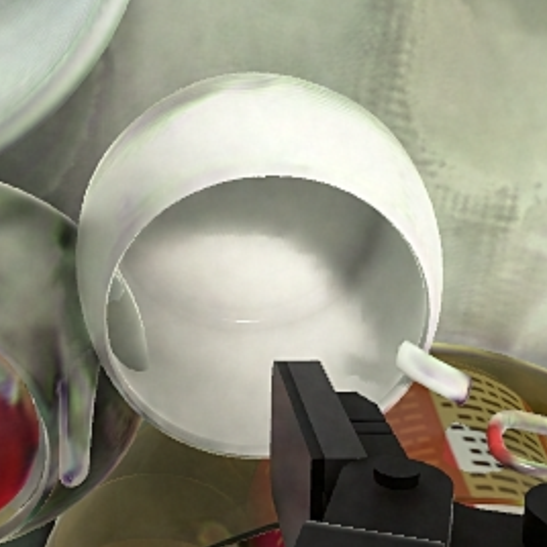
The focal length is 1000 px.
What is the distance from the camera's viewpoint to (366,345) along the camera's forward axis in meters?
0.331

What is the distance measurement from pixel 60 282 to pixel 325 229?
99 mm

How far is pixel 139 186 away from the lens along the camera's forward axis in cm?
26.1

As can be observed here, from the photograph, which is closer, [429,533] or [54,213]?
[429,533]

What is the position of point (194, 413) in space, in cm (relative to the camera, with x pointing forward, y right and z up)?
(31.2, -2.4, -4.3)

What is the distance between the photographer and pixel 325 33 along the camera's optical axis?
1.034 ft

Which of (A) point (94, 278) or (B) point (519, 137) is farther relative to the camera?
(B) point (519, 137)

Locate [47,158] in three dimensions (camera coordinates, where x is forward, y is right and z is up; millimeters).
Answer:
(326, -75, 38)

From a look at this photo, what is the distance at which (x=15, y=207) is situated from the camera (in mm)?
285

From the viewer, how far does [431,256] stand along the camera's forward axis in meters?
0.272

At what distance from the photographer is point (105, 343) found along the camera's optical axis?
271 mm

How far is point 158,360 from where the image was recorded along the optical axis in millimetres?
329

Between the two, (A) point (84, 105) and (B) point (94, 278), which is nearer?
(B) point (94, 278)

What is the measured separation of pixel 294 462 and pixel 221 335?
22.1 cm

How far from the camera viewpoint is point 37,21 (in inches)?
10.82

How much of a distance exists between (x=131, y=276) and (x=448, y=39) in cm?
12.9

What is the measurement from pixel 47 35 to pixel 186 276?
118 millimetres
